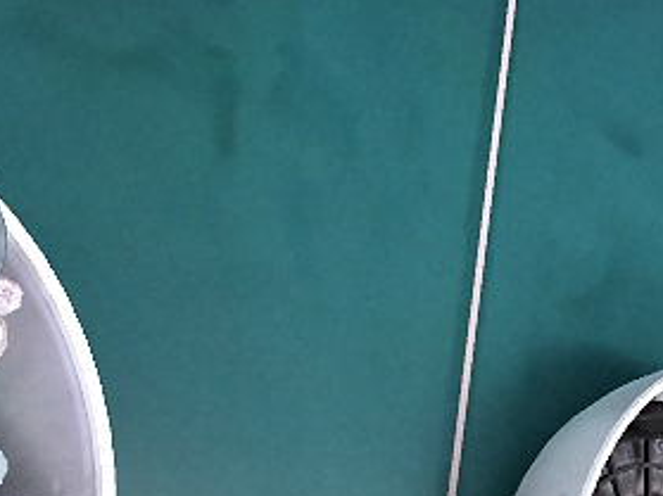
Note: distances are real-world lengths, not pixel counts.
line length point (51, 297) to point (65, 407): 0.7 inches
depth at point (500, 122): 15.8 inches
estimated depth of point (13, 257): 9.3 inches
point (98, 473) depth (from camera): 9.3 inches
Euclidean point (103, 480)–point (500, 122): 7.6 inches
